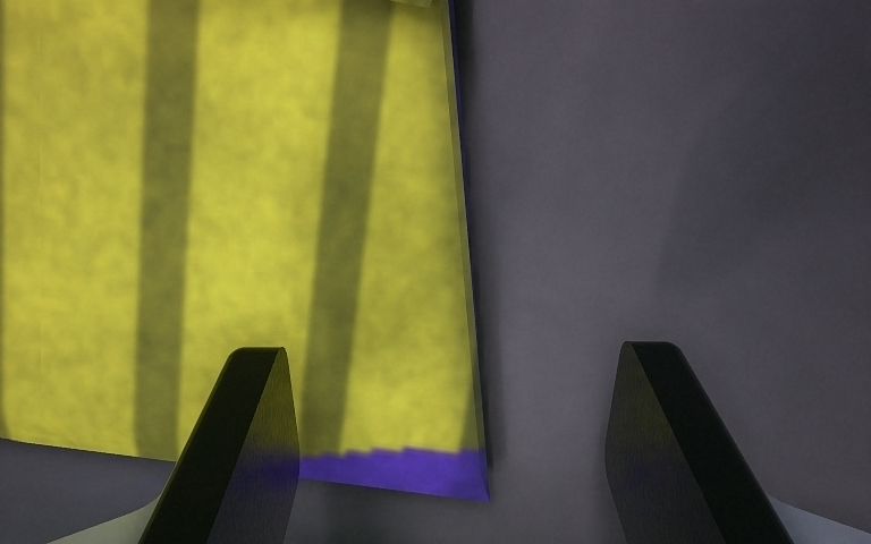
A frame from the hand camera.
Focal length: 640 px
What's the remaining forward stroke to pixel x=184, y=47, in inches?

1.0 in

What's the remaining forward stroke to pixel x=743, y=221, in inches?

1.1 in

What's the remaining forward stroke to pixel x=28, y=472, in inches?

0.6 in

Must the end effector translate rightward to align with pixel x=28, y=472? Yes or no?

no

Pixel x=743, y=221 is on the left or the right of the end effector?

right

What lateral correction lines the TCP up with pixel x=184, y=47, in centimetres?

3.6 cm left

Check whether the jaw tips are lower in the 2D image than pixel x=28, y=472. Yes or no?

no

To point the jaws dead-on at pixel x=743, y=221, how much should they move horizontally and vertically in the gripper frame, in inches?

1.9 in right; 0.5 in up

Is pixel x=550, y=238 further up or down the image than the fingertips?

up

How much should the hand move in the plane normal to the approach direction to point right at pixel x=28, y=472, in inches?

2.9 in left; 1.2 in down

